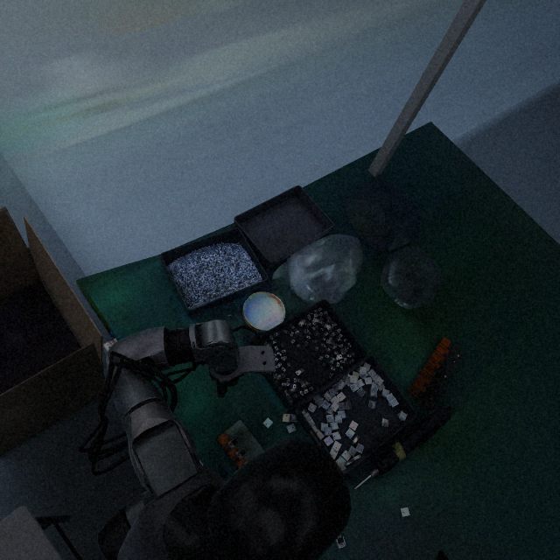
Could you estimate how far the empty tray at pixel [294, 230] is from the camera? No need to be exact. Don't use digits. -> One hundred twenty-six centimetres
By how much does the camera's distance to the clear bag at pixel [337, 262] exceed its distance to the spot at [206, 434]? No need to be exact. Don't use digits. -> Twenty-six centimetres
Need the closer of the spot at [84, 267] and the spot at [100, 491] to the camera. -> The spot at [100, 491]
Depth estimate for the spot at [22, 407], please. No need to be exact. Don't use digits. -> One hundred thirty-two centimetres
From the camera, how far is the spot at [398, 541]? No need to be exact. Don't use digits. -> Ninety-six centimetres
Tell me the distance between the spot at [206, 434] and the empty tray at pixel [294, 230]. No need to be exact. Don't use digits. -> Fifty-five centimetres
